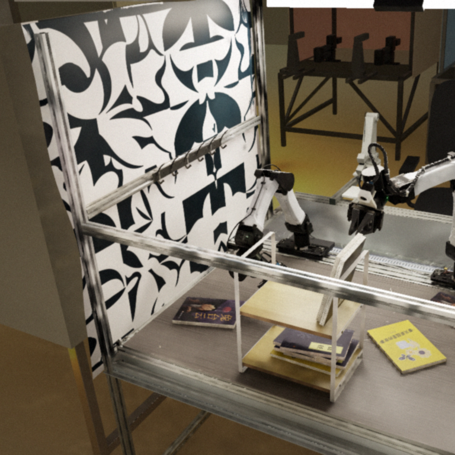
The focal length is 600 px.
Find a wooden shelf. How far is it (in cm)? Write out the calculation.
Pixel: (268, 301)
Opposite edges: (236, 325), (362, 356)
Size in the image = √((362 - 236)² + (356 - 325)²) = 130 px
Real size ≈ 37.3 cm
Depth = focal length × real size / size in the image = 600 × 37.3 / 130 = 172.2 cm
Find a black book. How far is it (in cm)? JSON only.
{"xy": [349, 257], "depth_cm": 144.6}
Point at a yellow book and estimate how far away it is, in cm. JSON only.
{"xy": [417, 355], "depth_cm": 171.8}
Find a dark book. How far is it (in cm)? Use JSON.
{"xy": [226, 311], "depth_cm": 197.2}
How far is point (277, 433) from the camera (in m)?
1.625
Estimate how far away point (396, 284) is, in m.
2.101
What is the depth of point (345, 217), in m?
2.617
